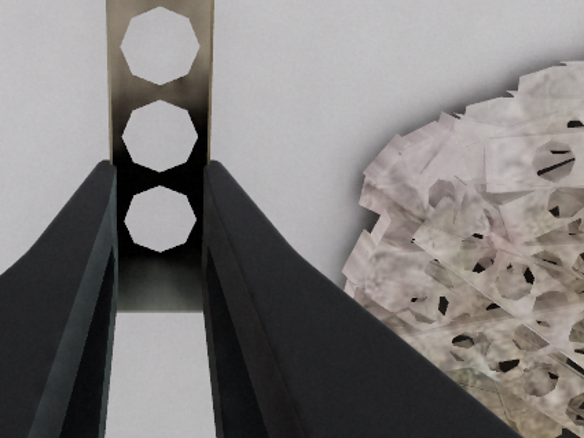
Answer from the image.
Between the point at 566,278 and the point at 74,360, the one more in the foreground is the point at 74,360.
Between the point at 72,247 and the point at 399,45, the nearer to the camera turns out to be the point at 72,247.
The estimated depth of the point at 489,213 from the camera is 8 inches.
